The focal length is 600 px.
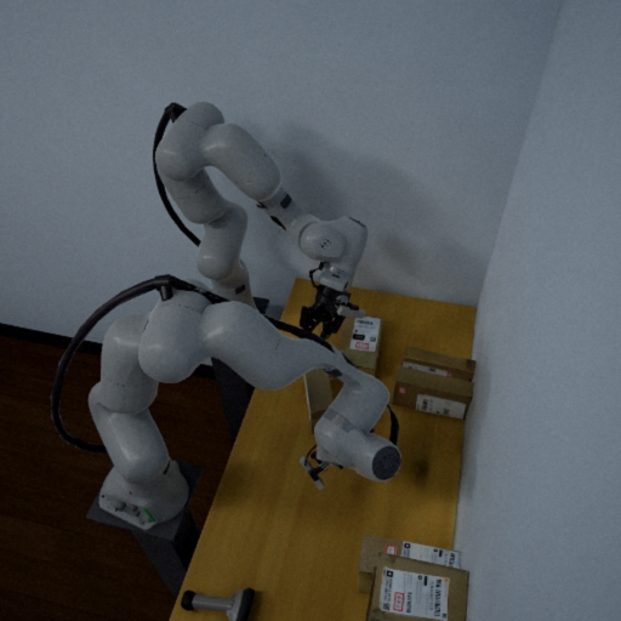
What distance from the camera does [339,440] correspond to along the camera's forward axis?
1.173 meters

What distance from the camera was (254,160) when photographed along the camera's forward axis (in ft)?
4.465

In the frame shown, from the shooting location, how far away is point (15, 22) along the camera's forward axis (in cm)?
158.5

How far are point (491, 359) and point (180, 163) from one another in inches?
32.28

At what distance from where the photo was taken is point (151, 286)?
3.533 ft

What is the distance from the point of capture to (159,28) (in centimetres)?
149.2

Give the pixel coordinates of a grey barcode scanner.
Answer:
(233,605)

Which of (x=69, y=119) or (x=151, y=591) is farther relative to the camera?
(x=151, y=591)

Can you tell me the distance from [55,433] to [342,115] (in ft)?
5.960

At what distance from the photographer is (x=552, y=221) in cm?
91.0

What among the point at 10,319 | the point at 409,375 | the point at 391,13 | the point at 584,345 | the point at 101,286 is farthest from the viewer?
the point at 10,319

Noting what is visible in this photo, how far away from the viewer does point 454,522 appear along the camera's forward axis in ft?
4.802

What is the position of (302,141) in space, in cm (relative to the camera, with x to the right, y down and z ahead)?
(-2.1, -46.1, 163.2)

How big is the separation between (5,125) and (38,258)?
62.0cm

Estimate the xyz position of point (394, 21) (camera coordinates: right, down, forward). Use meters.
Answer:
(0.188, -0.645, 1.335)

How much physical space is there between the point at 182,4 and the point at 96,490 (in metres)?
1.779

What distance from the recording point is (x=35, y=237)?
224.8 centimetres

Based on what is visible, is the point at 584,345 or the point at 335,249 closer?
the point at 584,345
